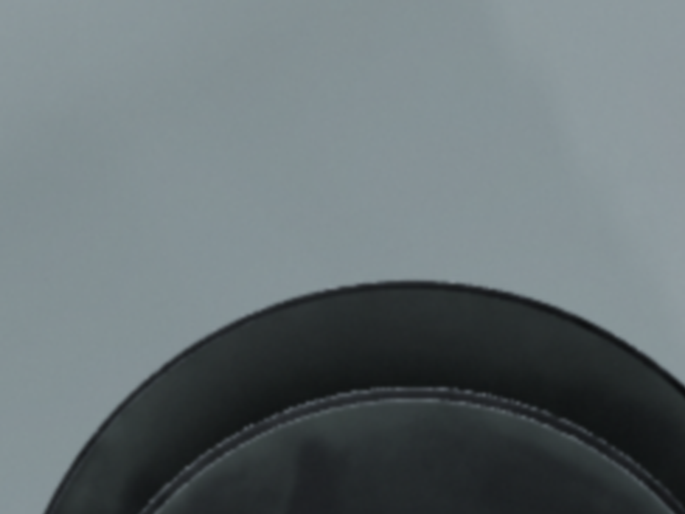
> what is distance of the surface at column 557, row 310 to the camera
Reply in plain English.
5.5 in, roughly.
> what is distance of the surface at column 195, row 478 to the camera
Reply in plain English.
4.8 in, roughly.
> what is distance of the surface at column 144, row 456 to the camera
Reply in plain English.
5.5 in, roughly.
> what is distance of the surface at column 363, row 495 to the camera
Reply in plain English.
4.6 in, roughly.
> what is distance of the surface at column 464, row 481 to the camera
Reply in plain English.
4.6 in, roughly.
